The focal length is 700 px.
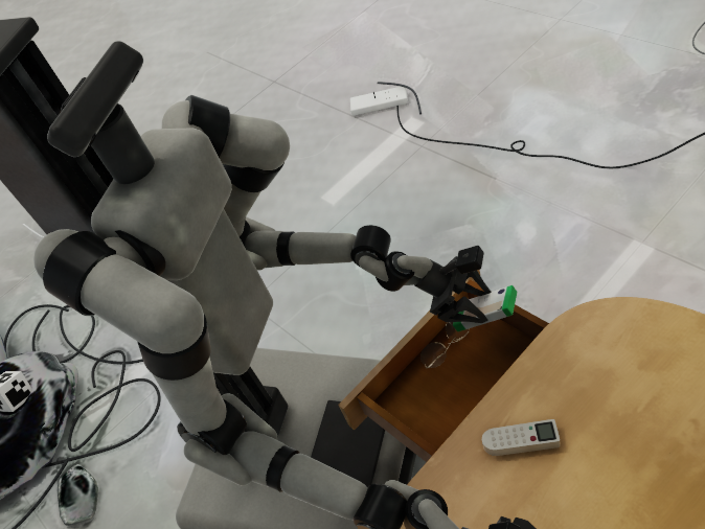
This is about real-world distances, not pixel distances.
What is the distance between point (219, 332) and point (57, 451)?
44.16 inches

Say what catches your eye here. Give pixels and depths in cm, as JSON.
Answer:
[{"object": "white power strip", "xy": [360, 107], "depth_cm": 255.8}, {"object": "wire rimmed glasses", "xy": [434, 354], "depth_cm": 144.5}, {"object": "white remote control", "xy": [527, 435], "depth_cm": 115.2}]

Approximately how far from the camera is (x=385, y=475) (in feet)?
4.830

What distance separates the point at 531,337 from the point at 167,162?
0.827 meters

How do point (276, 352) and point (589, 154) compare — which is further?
point (589, 154)

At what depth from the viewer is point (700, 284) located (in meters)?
1.792

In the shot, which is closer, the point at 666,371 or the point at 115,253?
the point at 115,253

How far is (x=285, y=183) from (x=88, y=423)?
1.006 metres

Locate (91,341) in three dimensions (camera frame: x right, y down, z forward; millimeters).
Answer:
(-814, 240, 2178)

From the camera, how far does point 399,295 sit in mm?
2003

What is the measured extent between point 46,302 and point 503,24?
77.10 inches

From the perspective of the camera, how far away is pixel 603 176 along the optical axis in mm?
2105

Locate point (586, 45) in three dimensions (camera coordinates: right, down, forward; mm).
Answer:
(832, -780, 2517)

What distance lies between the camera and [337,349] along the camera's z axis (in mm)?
1934

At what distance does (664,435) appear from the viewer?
1.123 meters

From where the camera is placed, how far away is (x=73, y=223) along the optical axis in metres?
1.000

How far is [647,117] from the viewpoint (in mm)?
2215

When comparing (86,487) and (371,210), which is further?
(371,210)
